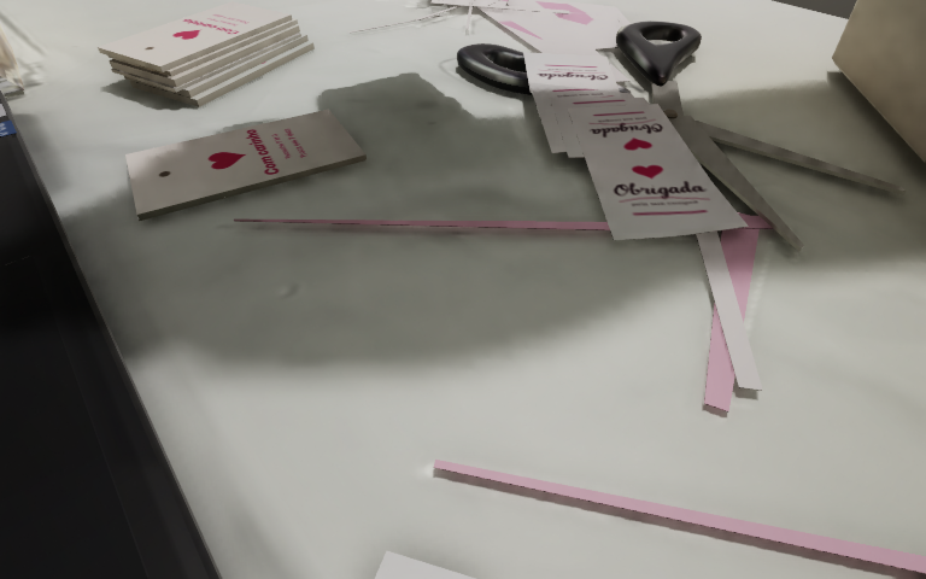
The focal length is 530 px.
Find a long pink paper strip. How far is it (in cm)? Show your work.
Position in the image: (509, 223)
Edges: (233, 220), (608, 226)
Apparent size = √((608 - 233)² + (226 - 220)²) = 375 px
Physical size ≈ 13.5 cm
Depth = focal length × physical size / apparent size = 530 × 13.5 / 375 = 19.1 cm
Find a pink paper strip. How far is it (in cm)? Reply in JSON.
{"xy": [570, 491], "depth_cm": 11.8}
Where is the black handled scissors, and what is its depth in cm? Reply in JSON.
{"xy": [687, 40], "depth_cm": 29.3}
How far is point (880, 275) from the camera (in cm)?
17.4
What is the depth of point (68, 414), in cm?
11.9
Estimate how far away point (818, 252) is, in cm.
18.2
